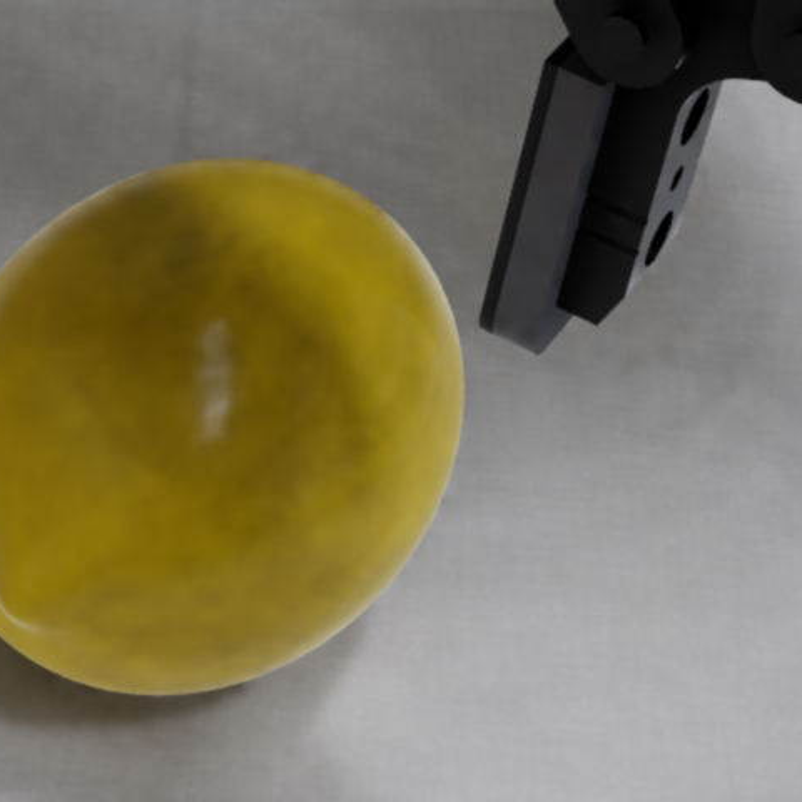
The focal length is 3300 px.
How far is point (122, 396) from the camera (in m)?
0.378
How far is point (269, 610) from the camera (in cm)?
38.7
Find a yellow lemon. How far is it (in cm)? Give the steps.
Location: (266, 488)
Edge pixels: (18, 249), (371, 603)
Size in the image = √((371 − 18)² + (603 − 249)²) = 500 px
Actual size ≈ 6.0 cm
Distance from the camera = focal length × actual size ÷ size in the image = 3300 × 6.0 ÷ 500 = 39.6 cm
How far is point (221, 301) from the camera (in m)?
0.384
